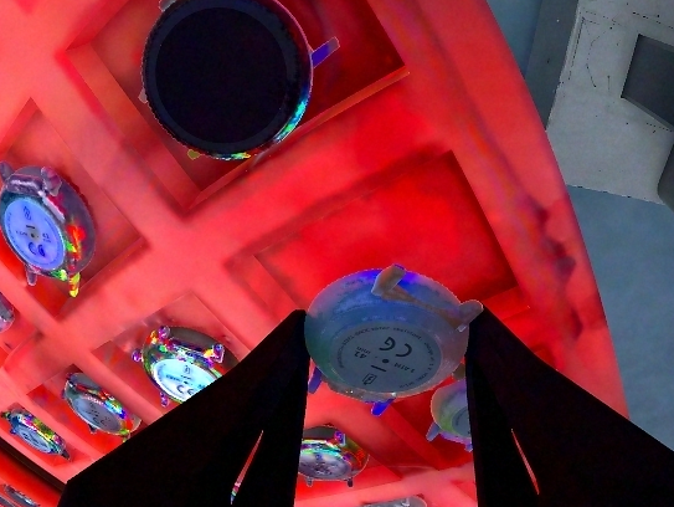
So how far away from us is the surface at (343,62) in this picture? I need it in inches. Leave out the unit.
3.9
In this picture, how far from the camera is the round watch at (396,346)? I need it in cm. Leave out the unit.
10.3
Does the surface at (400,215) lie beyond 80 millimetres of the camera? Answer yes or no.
Yes.
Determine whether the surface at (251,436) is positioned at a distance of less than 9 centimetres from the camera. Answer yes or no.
Yes.
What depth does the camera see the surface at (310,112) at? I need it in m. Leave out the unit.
0.108
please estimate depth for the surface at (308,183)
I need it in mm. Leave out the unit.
107
